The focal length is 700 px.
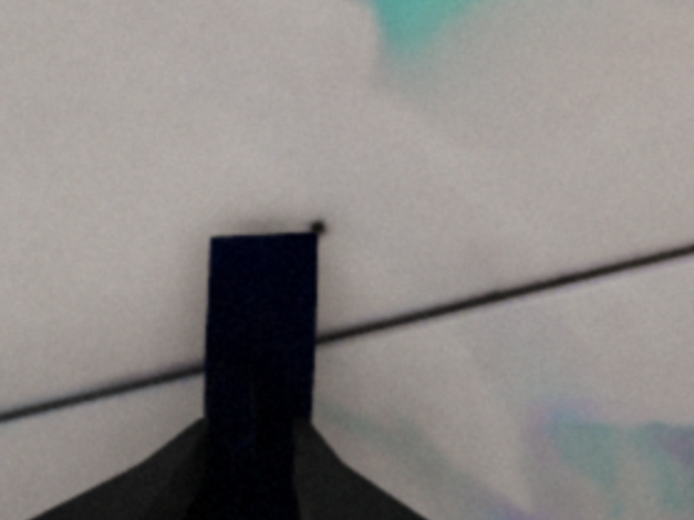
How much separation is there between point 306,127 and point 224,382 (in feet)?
0.21

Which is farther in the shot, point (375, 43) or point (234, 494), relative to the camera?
point (375, 43)

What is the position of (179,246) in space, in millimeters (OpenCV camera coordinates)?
(-41, -3, 168)

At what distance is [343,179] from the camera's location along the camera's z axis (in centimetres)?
17.0

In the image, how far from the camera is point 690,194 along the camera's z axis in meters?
0.18

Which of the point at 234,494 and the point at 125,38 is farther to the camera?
the point at 125,38

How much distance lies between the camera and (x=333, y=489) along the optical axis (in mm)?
103

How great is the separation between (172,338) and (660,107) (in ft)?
0.43

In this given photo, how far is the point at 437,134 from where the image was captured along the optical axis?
0.560 feet

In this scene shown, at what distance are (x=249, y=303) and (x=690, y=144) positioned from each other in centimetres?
11.3

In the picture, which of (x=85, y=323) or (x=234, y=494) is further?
(x=85, y=323)

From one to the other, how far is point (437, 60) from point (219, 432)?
9.9cm

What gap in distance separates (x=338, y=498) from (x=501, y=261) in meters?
0.09

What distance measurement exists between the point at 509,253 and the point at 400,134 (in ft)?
0.13

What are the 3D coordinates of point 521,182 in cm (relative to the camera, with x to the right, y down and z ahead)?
(4.2, -1.9, 17.4)

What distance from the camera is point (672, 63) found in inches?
6.84

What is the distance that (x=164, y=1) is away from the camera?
6.37 inches

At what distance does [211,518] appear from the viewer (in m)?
0.14

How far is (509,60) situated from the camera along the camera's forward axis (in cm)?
17.0

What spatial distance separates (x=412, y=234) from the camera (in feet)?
0.57

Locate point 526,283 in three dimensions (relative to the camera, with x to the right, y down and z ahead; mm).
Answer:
(44, 6, 176)
